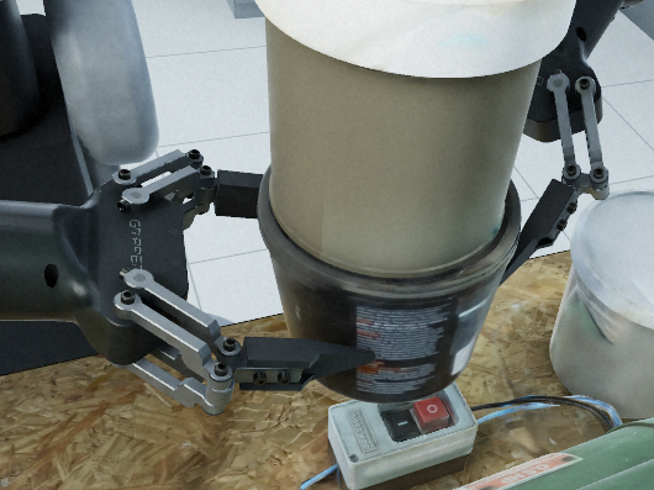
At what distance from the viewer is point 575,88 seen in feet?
1.183

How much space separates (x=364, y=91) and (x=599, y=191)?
163 mm

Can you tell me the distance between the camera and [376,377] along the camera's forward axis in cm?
34.8

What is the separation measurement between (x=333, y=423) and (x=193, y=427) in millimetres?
109

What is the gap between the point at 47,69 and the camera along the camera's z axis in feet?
1.962

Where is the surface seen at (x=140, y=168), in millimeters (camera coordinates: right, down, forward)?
(-84, -34, 364)

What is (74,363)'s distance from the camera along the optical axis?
0.545 metres

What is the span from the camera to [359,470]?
43.1 centimetres

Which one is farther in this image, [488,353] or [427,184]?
[488,353]

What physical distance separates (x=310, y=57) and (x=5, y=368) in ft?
2.015

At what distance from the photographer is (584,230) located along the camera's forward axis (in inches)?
18.78

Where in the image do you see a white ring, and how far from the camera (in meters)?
(464,20), 0.221 meters

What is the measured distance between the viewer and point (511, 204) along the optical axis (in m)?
0.336

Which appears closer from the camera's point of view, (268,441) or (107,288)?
(107,288)

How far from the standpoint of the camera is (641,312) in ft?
1.395

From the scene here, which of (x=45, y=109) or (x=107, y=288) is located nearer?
(x=107, y=288)

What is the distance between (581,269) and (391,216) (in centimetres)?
22.2

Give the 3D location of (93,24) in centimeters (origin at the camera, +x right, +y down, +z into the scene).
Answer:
(-15.1, -14.5, 53.5)
